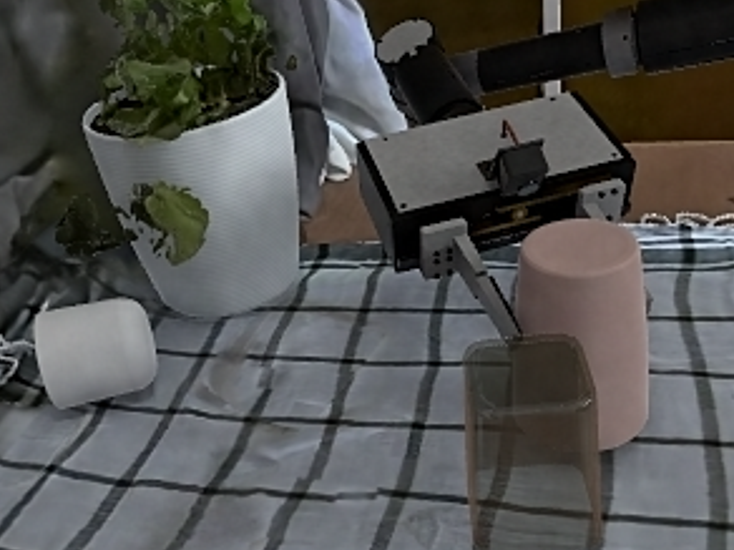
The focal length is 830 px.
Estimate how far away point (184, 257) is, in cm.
53.1
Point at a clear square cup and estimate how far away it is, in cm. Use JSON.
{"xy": [536, 490], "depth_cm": 38.7}
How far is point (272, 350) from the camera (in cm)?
59.1
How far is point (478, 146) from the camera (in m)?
0.521
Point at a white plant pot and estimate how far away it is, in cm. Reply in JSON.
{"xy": [230, 232], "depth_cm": 58.4}
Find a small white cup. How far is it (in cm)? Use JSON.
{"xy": [74, 350], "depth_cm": 53.1}
